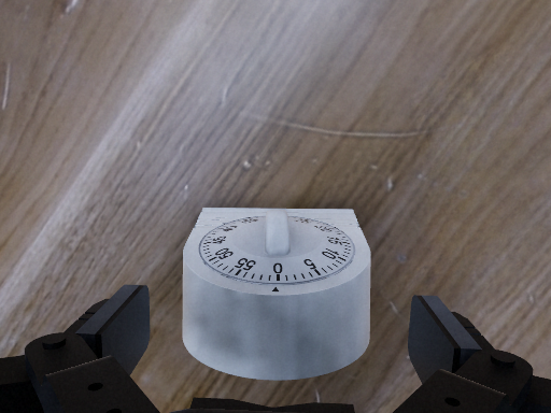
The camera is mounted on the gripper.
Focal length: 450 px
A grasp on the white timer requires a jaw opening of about 7.1 centimetres.
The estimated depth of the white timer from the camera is 15.6 centimetres.
